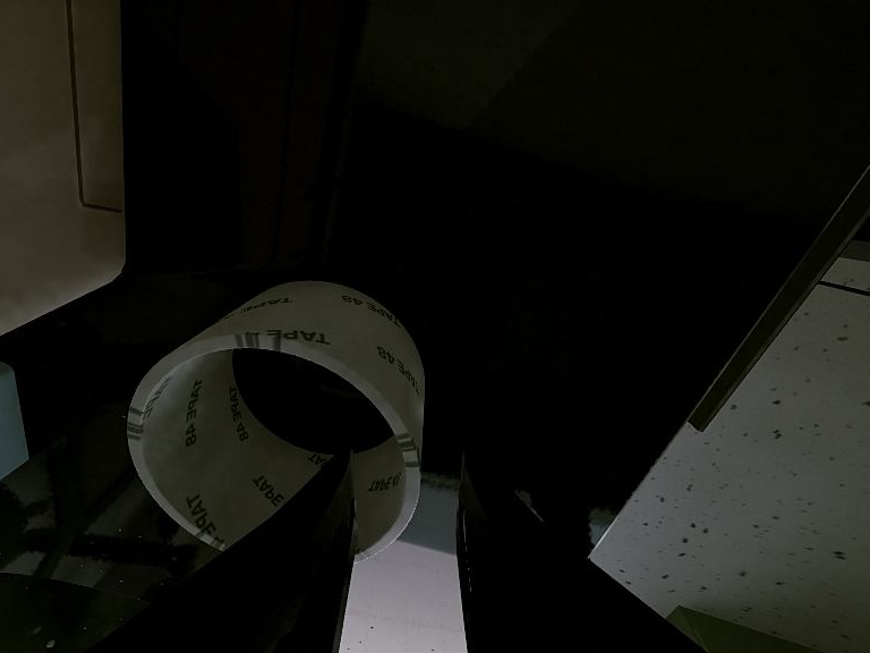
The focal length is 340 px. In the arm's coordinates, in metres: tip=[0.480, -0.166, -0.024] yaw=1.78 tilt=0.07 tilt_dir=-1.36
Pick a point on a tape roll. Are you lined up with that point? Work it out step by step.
Tape roll: at (247, 471)
Spot straight below the gripper: (414, 392)
Offset right in the image ≈ -0.058 m
Offset up in the image ≈ -0.023 m
Image right, in the arm's axes = (cos(yaw), sin(yaw)) = (cos(1.78), sin(1.78)) = (-0.208, 0.978)
Image up, in the arm's axes = (-sin(yaw), cos(yaw)) = (-0.978, -0.208)
Move = offset right × image right + offset up × image up = -0.058 × (-0.208, 0.978) + (-0.023) × (-0.978, -0.208) = (0.035, -0.052) m
Target = tip + move = (0.480, -0.166) + (0.035, -0.052) = (0.515, -0.218) m
Length of the move = √(0.035² + (-0.052)²) = 0.063 m
Lined up (within 0.02 m)? 0.063 ≥ 0.02, so no
